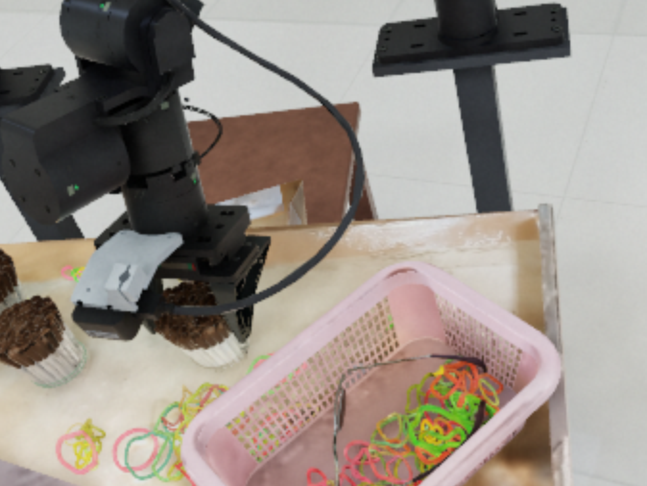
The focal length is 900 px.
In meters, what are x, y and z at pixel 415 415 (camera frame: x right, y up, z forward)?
(0.066, -0.123, 0.650)

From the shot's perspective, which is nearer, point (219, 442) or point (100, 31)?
point (100, 31)

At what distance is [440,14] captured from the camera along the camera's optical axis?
93.0 cm

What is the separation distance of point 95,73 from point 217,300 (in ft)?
0.599

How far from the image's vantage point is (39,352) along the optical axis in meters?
0.727

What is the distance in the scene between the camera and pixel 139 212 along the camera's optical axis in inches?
25.25

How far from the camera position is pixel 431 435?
2.083 ft

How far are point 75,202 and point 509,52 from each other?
0.529 meters

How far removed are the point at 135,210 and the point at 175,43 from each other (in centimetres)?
13.2

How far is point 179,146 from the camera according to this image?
0.626 meters

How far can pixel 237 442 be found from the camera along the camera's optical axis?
0.644 m

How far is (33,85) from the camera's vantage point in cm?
109.4

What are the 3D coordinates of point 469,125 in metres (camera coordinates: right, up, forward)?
(0.168, 0.134, 1.026)

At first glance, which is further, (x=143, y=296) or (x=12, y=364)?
(x=12, y=364)

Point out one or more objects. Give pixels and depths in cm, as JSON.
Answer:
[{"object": "pink basket", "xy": [269, 481], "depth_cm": 64.8}, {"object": "coloured rubber bands", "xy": [181, 406], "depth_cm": 70.7}]

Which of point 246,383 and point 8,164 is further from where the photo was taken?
point 246,383

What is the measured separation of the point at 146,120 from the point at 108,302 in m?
0.123

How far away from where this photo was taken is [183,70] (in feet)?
1.944
